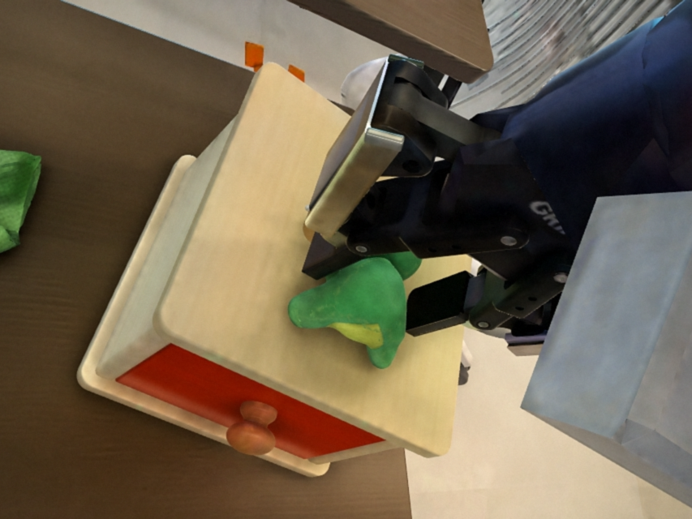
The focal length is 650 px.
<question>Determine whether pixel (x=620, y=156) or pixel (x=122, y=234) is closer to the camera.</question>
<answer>Pixel (x=620, y=156)</answer>
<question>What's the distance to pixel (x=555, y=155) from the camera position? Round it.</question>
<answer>16 cm</answer>
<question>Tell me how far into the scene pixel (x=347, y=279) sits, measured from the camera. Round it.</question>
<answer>26 cm</answer>
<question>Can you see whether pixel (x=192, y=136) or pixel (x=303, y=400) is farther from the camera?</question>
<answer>Pixel (x=192, y=136)</answer>
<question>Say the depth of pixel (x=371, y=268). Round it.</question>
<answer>27 cm</answer>
